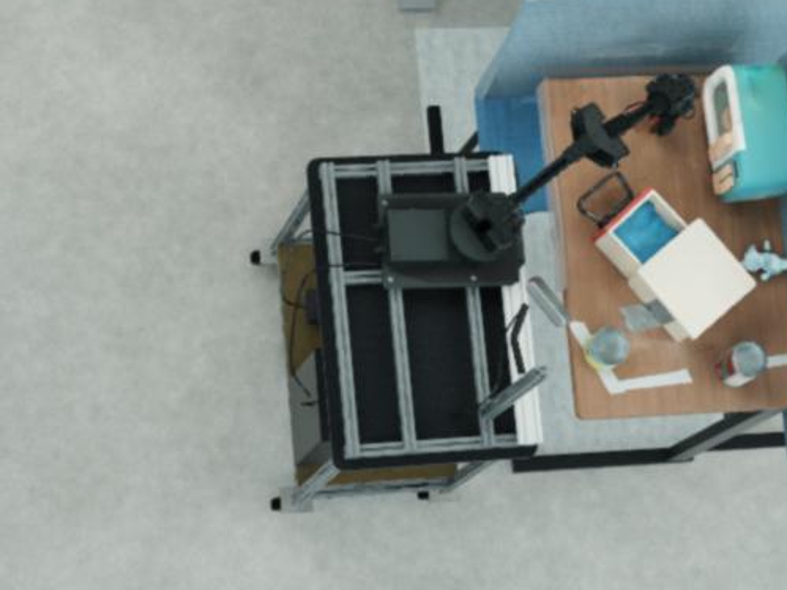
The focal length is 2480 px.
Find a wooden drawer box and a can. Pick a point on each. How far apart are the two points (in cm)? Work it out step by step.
Wooden drawer box: at (683, 264), depth: about 411.1 cm
Can: at (604, 344), depth: about 409.6 cm
Offset across the image: about 18.6 cm
Depth offset = 411.1 - 409.6 = 1.5 cm
Distance = sqrt(offset across the image^2 + depth offset^2) = sqrt(18.6^2 + 1.5^2) = 18.7 cm
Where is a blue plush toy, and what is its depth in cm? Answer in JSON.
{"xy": [772, 265], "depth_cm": 422.3}
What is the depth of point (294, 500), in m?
4.524
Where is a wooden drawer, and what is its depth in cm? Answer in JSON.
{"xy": [607, 242], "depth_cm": 414.1}
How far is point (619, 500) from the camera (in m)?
4.779
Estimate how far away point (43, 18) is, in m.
4.747
